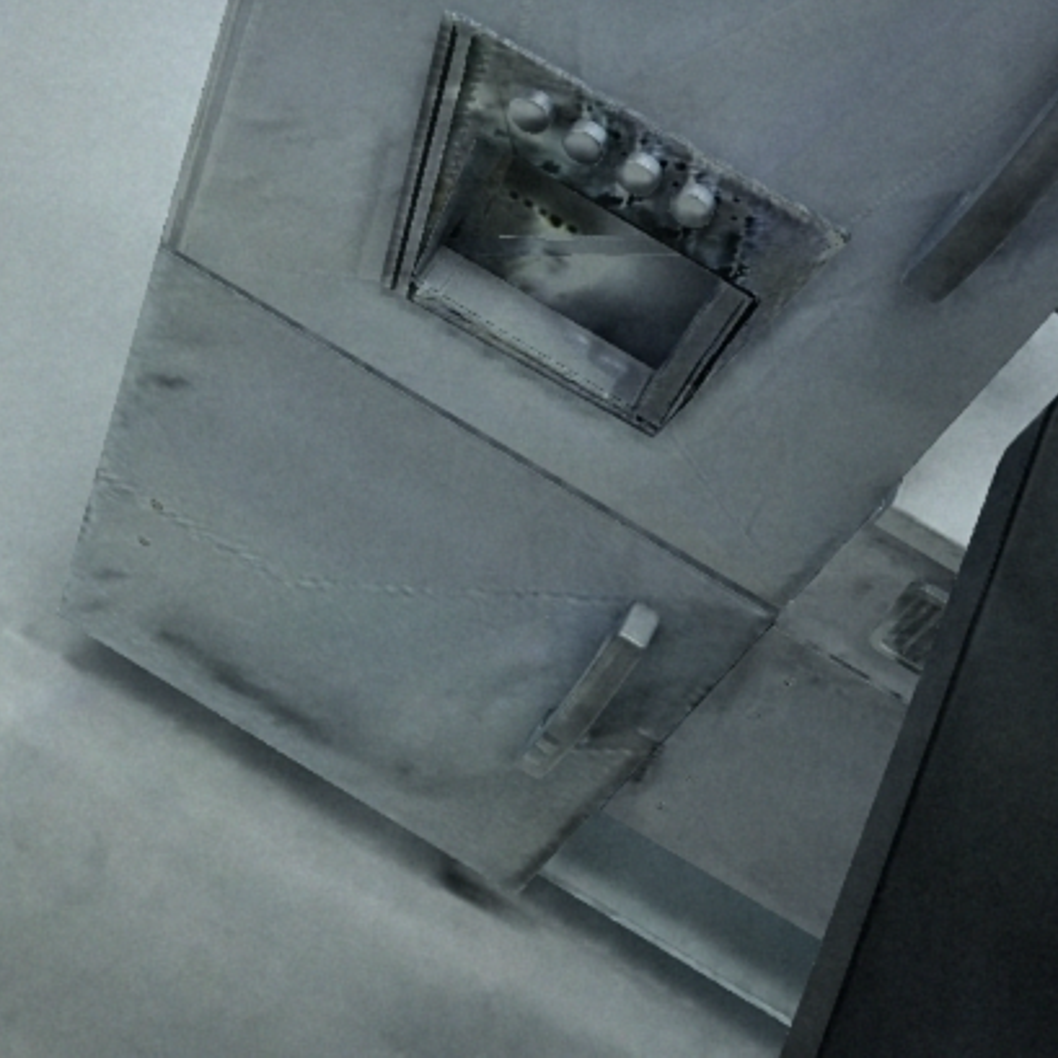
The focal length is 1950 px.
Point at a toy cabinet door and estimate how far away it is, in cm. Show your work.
Pixel: (438, 627)
Edges: (108, 431), (649, 753)
Span in the image = √((649 − 108)² + (753 − 431)²) = 630 px
True span ≈ 25.7 cm
Depth = focal length × true span / span in the image = 1950 × 25.7 / 630 = 79.5 cm
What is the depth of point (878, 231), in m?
0.550
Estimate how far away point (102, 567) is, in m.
0.885
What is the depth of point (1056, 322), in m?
0.688
